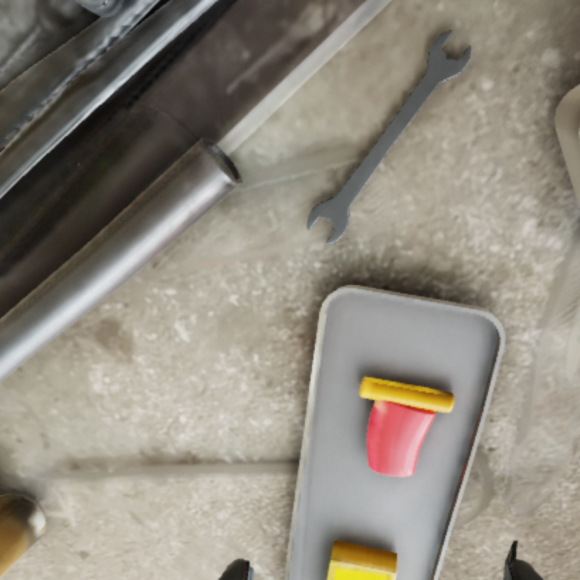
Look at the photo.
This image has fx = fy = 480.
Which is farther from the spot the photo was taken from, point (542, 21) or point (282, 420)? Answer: point (282, 420)
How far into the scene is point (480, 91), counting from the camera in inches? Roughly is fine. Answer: 8
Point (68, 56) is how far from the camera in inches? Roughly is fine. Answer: 9
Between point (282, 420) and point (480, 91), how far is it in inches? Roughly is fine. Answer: 7
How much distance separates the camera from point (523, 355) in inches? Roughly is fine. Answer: 8
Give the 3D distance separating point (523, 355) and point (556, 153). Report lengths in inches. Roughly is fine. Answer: 4
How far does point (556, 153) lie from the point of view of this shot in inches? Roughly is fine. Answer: 7
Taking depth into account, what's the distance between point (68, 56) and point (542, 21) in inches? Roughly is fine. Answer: 8
